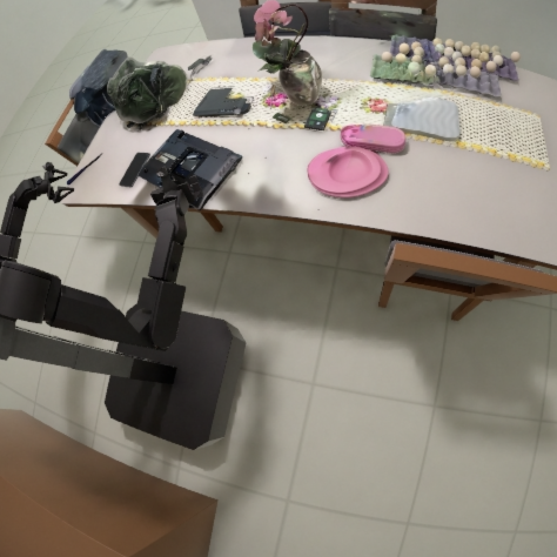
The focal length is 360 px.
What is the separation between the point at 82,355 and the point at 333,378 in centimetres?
112.7

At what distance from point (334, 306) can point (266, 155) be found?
2.826 feet

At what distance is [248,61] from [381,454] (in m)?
1.906

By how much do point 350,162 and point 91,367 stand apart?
106.3 centimetres

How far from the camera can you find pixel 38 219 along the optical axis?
2495mm

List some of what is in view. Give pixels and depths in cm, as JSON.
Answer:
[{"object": "cream crocheted table runner", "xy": [357, 100], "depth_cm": 121.5}, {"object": "chair", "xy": [454, 270], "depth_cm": 74.2}]

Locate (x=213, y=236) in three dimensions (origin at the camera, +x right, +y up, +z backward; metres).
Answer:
(-0.376, 0.243, -2.042)

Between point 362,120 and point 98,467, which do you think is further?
point 98,467

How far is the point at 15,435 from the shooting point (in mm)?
1470

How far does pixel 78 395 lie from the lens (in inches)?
74.96

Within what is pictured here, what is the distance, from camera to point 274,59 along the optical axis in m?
1.005

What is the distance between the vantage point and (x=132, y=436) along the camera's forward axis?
1752mm

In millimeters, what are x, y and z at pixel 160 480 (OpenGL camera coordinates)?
(-650, -1049, -1624)

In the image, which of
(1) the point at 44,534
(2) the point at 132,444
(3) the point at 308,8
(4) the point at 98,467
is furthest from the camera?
(2) the point at 132,444

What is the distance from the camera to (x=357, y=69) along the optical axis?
128.0 centimetres

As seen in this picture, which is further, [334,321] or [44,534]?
[334,321]

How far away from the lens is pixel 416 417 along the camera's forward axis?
1.504 meters

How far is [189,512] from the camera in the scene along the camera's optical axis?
4.261 feet
